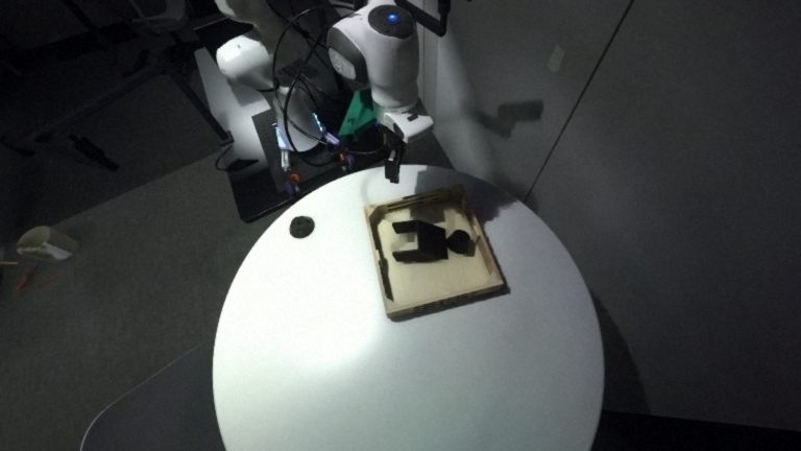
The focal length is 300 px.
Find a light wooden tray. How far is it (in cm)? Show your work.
Location: (459, 283)
Endpoints: (418, 193), (445, 303)
Size in pixels = sqrt((445 - 418)**2 + (303 - 193)**2) = 113 px
Real size ~ 30.5 cm
Depth = focal length * real size / size in pixels = 300 * 30.5 / 113 = 81.0 cm
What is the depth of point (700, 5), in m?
0.60
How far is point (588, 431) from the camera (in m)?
0.60
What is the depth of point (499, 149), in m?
1.55
